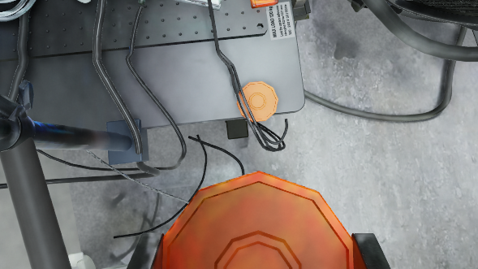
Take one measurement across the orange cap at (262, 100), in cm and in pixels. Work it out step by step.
Physical size ≈ 6.0 cm
Edge pixels: (254, 82), (270, 116)
Size in pixels = sqrt((270 - 254)^2 + (116 - 82)^2) = 38 px
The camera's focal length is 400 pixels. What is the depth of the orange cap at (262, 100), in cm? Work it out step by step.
Depth = focal length * physical size / size in pixels = 400 * 6.0 / 38 = 63.2 cm
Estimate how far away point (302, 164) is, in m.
1.349
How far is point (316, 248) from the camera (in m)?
0.122
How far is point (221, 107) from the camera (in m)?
0.624
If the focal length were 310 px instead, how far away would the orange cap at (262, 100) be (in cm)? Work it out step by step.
Depth = focal length * physical size / size in pixels = 310 * 6.0 / 38 = 48.9 cm
